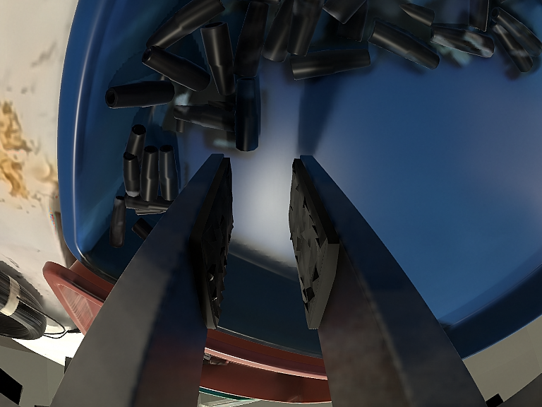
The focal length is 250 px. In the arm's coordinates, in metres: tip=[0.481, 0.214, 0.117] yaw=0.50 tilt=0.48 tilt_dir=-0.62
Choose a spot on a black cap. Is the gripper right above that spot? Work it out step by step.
Black cap: pixel (246, 88)
Going straight down, the gripper lands at: (249, 152)
Error right in the picture: about -0.001 m
Error up in the picture: about 0.027 m
Picture right, in the arm's axes = (cos(yaw), sin(yaw)) = (cos(0.50), sin(0.50)) = (0.878, 0.479)
Picture up, in the arm's axes = (-sin(yaw), cos(yaw)) = (-0.479, 0.878)
Move = error right * picture right + error up * picture up = -0.001 * (0.878, 0.479) + 0.027 * (-0.479, 0.878) = (-0.014, 0.023) m
New position = tip + move = (0.481, 0.214) + (-0.014, 0.023) = (0.467, 0.237) m
Distance to move = sqrt((-0.014)^2 + 0.023^2) = 0.027 m
Lined up (within 0.02 m)? 0.027 >= 0.02, so no
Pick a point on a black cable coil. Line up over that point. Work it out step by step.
Black cable coil: pixel (29, 316)
Going straight down, the gripper lands at: (249, 152)
Error right in the picture: about -0.240 m
Error up in the picture: about -0.143 m
Picture right, in the arm's axes = (cos(yaw), sin(yaw)) = (cos(0.50), sin(0.50)) = (0.878, 0.479)
Picture up, in the arm's axes = (-sin(yaw), cos(yaw)) = (-0.479, 0.878)
Move = error right * picture right + error up * picture up = -0.240 * (0.878, 0.479) + (-0.143) * (-0.479, 0.878) = (-0.142, -0.241) m
New position = tip + move = (0.481, 0.214) + (-0.142, -0.241) = (0.339, -0.027) m
Distance to move = sqrt((-0.142)^2 + (-0.241)^2) = 0.280 m
Lined up before the move (within 0.02 m)? 0.280 >= 0.02, so no
